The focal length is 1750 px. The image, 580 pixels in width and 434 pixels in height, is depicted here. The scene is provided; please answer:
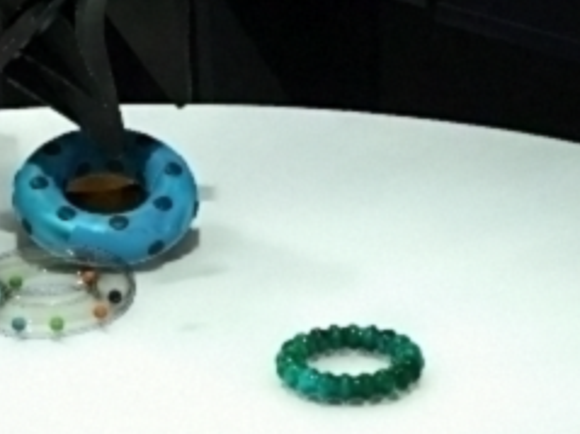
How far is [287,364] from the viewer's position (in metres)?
0.76

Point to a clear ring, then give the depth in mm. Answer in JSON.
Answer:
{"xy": [23, 309], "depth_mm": 804}

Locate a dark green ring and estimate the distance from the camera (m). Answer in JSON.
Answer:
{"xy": [304, 377], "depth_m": 0.746}

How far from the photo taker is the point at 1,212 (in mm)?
988

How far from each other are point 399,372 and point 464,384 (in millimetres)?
32

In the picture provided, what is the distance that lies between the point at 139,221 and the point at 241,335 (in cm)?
10.7

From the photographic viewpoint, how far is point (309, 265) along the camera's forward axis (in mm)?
898

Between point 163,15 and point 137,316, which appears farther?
point 163,15

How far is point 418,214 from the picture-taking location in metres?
0.97

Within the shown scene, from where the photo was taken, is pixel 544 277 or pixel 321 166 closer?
pixel 544 277

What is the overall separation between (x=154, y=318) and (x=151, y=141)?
13.4 centimetres

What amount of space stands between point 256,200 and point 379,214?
0.246 feet

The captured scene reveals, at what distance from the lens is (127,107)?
3.893 feet

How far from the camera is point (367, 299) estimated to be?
85.3cm

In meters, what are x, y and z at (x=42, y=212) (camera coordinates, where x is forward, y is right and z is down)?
(0.892, -0.127, -0.002)

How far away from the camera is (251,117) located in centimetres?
115.7

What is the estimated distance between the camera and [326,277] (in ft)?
2.89

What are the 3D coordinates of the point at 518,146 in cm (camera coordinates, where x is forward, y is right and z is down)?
(108.2, 14.1, -4.4)
